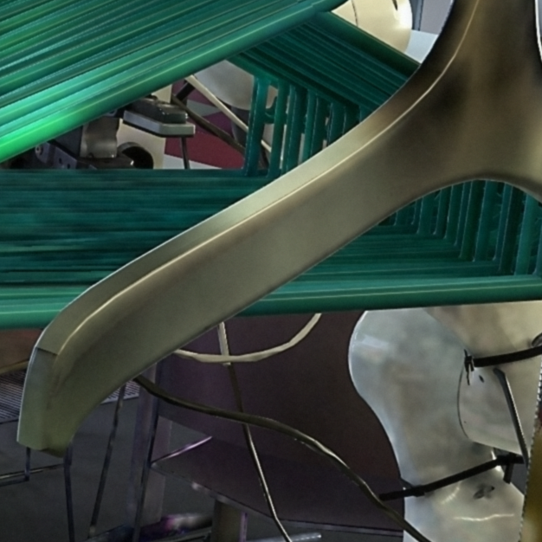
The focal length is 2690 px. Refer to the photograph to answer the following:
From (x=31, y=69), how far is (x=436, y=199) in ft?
1.051

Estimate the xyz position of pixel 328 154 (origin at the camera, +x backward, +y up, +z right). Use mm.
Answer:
(-879, 38, 19)

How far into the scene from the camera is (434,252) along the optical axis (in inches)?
46.46

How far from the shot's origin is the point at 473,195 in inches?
46.29

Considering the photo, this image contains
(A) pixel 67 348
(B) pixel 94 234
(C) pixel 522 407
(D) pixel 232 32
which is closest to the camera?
(A) pixel 67 348

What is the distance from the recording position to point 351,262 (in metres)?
1.143

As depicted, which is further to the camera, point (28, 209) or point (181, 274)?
point (28, 209)

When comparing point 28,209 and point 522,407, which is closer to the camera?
point 28,209

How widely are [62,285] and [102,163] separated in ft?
1.246

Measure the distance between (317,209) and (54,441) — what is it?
12.9 cm

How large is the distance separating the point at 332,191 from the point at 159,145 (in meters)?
0.663

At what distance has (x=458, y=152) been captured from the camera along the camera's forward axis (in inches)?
36.39

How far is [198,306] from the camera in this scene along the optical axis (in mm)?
832

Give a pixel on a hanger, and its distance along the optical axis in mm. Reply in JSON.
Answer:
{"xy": [484, 83], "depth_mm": 927}

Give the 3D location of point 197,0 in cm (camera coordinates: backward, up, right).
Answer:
(-105.4, 10.6, -2.9)

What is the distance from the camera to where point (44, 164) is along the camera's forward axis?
1432 mm

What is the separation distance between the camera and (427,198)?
120.8 cm

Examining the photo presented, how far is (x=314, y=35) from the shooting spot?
1.056m
